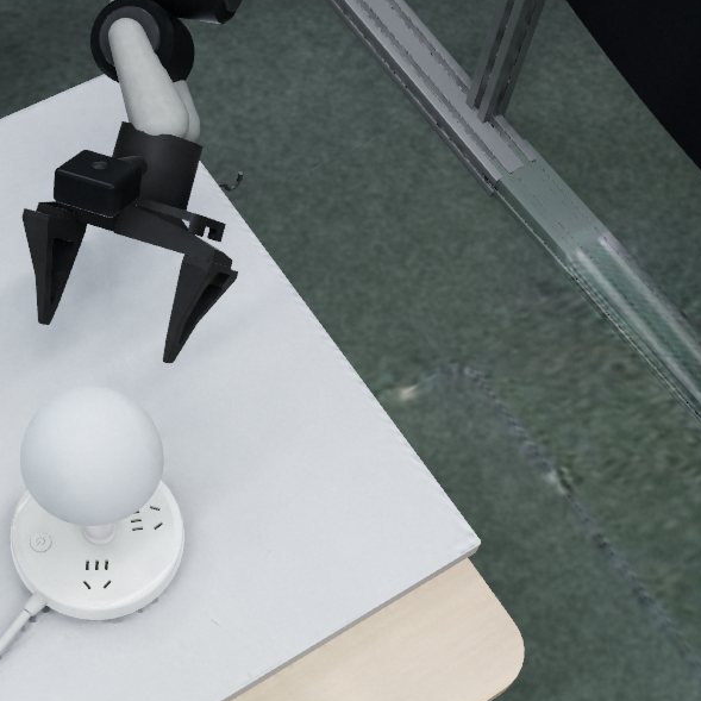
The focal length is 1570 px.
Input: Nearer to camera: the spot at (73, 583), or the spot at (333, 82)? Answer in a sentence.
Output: Comparing the spot at (73, 583) and the spot at (333, 82), the smaller distance from the camera belongs to the spot at (73, 583).
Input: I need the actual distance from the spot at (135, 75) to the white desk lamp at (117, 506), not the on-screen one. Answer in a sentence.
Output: A straight line from the spot at (135, 75) to the white desk lamp at (117, 506) would be 0.286 m long.
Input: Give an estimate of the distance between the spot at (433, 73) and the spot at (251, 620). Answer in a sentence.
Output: Going straight from the spot at (433, 73) to the spot at (251, 620) covers 1.173 m.
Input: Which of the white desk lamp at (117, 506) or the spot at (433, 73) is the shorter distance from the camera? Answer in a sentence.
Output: Of the white desk lamp at (117, 506) and the spot at (433, 73), the lower depth value goes to the white desk lamp at (117, 506).
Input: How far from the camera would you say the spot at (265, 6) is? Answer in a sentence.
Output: From the look of it, the spot at (265, 6) is 2.192 m from the camera.
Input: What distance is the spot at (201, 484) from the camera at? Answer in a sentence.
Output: The spot at (201, 484) has a depth from the camera of 1.156 m.
